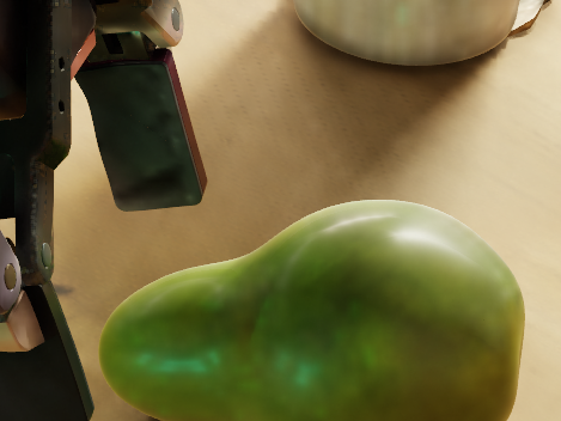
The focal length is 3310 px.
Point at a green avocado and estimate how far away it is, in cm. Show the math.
Position in the image: (396, 384)
Endpoints: (177, 271), (516, 393)
Apparent size = √((516 − 177)² + (393 − 271)²) = 360 px
Real size ≈ 8.2 cm
Depth = focal length × real size / apparent size = 3310 × 8.2 / 360 = 75.4 cm
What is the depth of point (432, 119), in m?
0.865
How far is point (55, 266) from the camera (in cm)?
80.3
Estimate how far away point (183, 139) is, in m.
0.760
